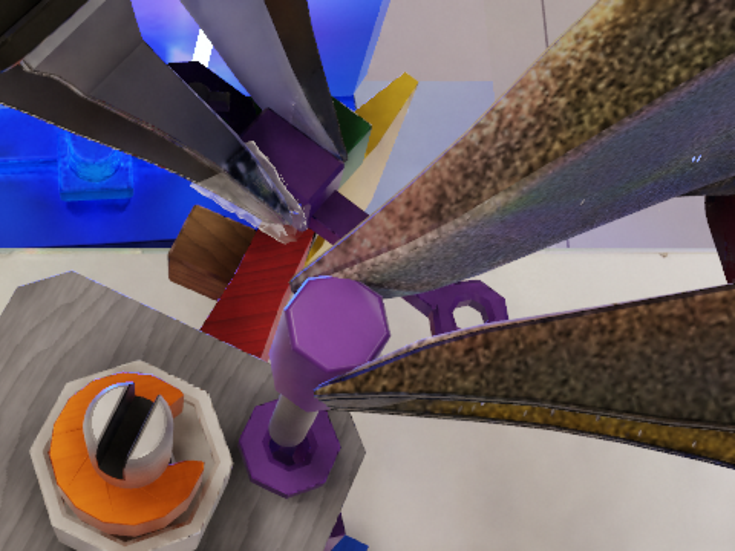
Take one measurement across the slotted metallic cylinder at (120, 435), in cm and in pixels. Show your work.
Actual size ≈ 1.4 cm
Endpoints: (84, 435), (173, 435)
Apparent size = 173 - 84 = 89 px
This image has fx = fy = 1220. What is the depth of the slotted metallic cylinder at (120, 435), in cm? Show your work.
Distance from the camera = focal length * actual size / apparent size = 1220 * 1.4 / 89 = 19.2 cm
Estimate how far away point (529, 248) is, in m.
0.176
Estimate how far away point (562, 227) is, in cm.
17.3
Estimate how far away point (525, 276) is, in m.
0.460
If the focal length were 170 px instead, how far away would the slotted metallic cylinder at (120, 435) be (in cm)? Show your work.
Distance from the camera = focal length * actual size / apparent size = 170 * 1.4 / 89 = 2.7 cm
